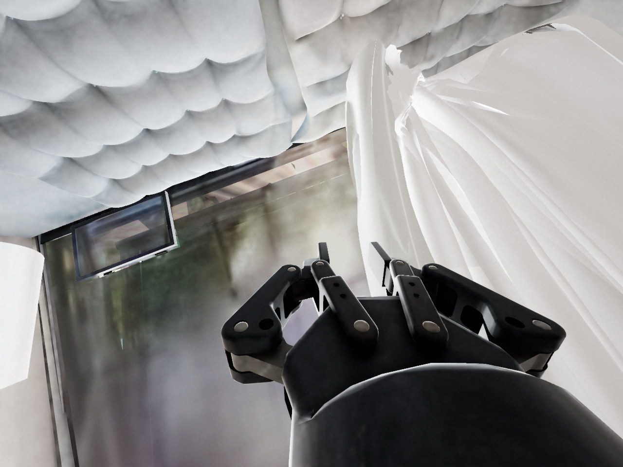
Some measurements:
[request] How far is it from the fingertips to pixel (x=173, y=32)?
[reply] 288 millimetres.
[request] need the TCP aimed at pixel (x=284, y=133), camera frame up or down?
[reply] Up.
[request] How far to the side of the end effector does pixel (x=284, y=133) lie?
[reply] Left: 86 millimetres.
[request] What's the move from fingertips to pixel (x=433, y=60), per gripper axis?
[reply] Right: 190 millimetres, up: 246 millimetres, forward: 274 millimetres.
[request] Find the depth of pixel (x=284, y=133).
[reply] 401 millimetres.
